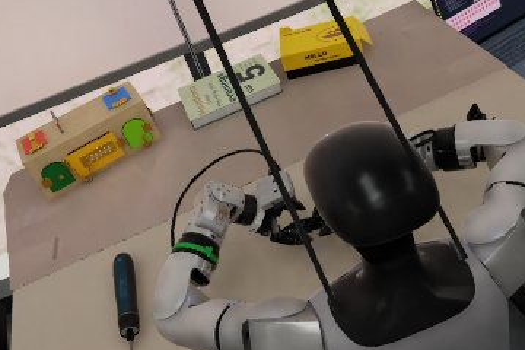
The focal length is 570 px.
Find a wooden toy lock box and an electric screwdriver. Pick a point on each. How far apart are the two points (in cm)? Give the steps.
Wooden toy lock box: at (67, 153), depth ≈ 133.9 cm
Electric screwdriver: at (124, 324), depth ≈ 100.6 cm
Offset across the image ≈ 34.9 cm
Depth offset = 133.9 − 100.6 = 33.3 cm
Straight-line distance = √(offset across the image² + depth offset²) = √(34.9² + 33.3²) = 48.2 cm
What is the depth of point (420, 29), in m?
1.519
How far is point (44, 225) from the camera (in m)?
1.317
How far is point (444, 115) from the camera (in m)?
1.248
